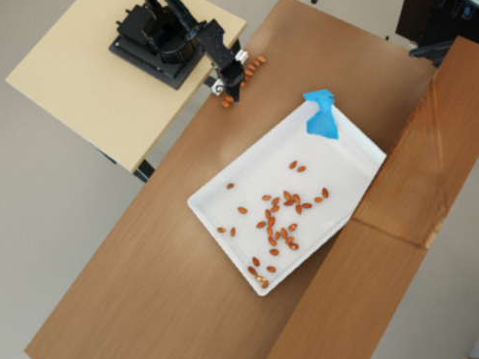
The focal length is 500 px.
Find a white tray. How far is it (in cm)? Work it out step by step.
Position in the image: (336, 147)
Edges: (223, 249), (358, 129)
Size in pixels = sqrt((358 - 223)^2 + (249 - 129)^2) = 181 px
Physical size: about 37.7 cm
Distance = focal length * physical size / size in pixels = 500 * 37.7 / 181 = 104.1 cm
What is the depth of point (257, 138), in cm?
112.1
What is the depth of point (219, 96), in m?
1.180
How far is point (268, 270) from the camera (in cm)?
100.0
